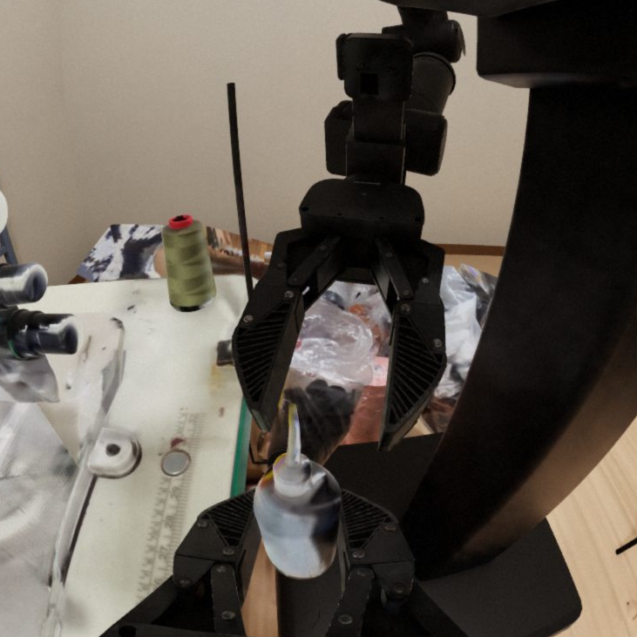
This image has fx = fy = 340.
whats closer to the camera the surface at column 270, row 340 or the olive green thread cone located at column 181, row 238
surface at column 270, row 340

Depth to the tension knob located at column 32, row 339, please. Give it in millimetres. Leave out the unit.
132

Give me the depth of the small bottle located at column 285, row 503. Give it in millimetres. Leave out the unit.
125

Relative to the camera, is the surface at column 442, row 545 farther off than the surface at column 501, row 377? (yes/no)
yes

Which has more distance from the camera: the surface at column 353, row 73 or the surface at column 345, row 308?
surface at column 345, row 308

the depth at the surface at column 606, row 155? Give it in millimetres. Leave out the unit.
142

